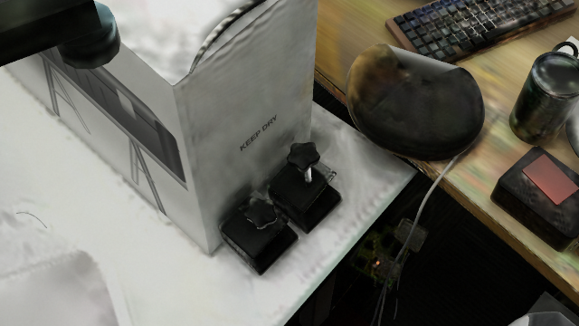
> Which of these two is further from the camera: the black case at <399, 117>, pixel <63, 115>? Answer in a sentence.
Pixel <63, 115> lies farther out.
> For this photo, is pixel <276, 23> or the black clamp at <294, 186> closer to the camera? Tell me briefly.
Pixel <276, 23>, by the look of it.
> camera to the black box at <545, 186> distance pls
Answer in a sentence.
That's 0.915 m.
> In this image, which is closer: pixel <398, 288> or the dark cup at <555, 81>? Answer in a sentence.
The dark cup at <555, 81> is in front.
> Quick sanity check: pixel <507, 34> more than 0.5 m out from the camera?
yes
> Say the depth of pixel <396, 248>. Answer in a sentence.
It's 1.695 m away.
